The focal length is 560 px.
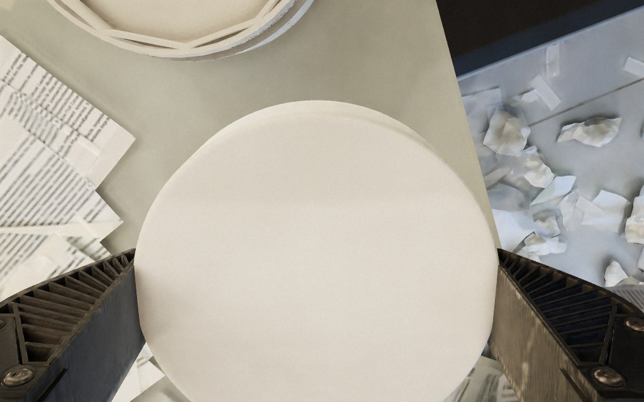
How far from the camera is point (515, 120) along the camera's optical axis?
0.973 meters

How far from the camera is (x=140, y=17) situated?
0.171m

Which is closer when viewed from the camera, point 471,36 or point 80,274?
point 80,274

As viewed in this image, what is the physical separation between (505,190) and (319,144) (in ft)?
3.118

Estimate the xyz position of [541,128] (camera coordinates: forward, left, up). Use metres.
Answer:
(1.021, -0.402, 0.133)

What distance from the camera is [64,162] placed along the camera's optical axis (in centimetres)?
26.0

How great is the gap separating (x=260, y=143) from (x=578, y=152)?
102.4 cm

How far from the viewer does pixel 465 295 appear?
0.501ft

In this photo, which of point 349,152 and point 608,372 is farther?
point 349,152

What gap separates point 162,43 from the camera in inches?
6.47

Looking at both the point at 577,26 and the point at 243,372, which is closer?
the point at 243,372

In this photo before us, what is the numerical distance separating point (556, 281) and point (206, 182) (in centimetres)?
9.2

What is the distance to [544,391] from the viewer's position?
0.120m

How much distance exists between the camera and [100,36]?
163 millimetres

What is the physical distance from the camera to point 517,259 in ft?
0.506

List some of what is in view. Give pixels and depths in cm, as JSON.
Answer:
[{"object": "crumpled paper", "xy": [516, 132], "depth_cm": 97.6}, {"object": "white strip", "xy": [550, 61], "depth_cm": 98.3}]

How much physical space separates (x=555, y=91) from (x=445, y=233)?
96.0 cm

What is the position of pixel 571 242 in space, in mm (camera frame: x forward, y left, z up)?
(1087, -486, -82)
